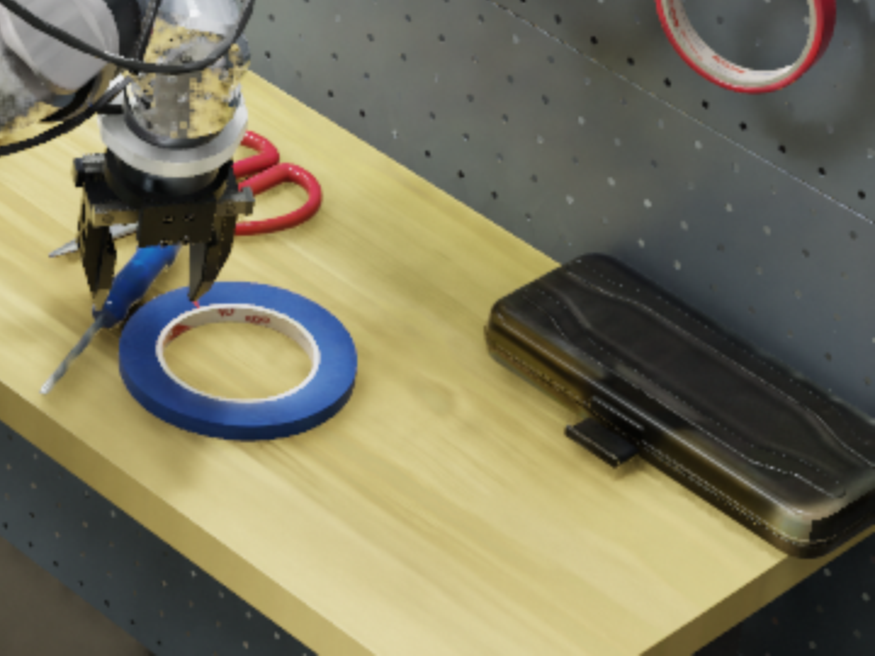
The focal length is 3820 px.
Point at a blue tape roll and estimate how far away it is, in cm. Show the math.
Position in the image: (171, 399)
Endpoints: (119, 362), (357, 362)
Size in pixels = 357 - 119 = 238 px
Physical size: about 12.1 cm
Distance from the camera = focal length * physical size / size in pixels = 3820 * 12.1 / 238 = 194.2 cm
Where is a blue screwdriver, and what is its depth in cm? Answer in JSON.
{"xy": [120, 295], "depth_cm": 195.9}
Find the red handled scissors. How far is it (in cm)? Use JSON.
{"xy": [261, 146], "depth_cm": 209.3}
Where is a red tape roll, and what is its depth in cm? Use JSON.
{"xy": [681, 40], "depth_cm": 184.0}
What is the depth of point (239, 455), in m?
1.89
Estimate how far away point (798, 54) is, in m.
1.85
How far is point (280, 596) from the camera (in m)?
1.81
